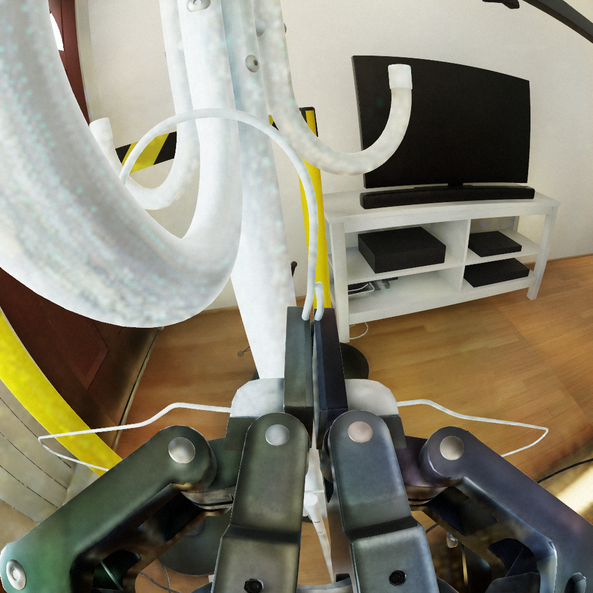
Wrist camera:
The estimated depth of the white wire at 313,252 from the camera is 0.07 m.
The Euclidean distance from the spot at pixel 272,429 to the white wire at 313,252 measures 0.04 m.
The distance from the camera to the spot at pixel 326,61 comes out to 1.08 m.
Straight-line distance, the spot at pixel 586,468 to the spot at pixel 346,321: 1.23 m.
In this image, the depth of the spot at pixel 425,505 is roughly 0.05 m.
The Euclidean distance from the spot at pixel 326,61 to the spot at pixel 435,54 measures 0.59 m.
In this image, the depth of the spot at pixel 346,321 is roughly 1.32 m.
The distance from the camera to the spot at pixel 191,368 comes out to 1.37 m.
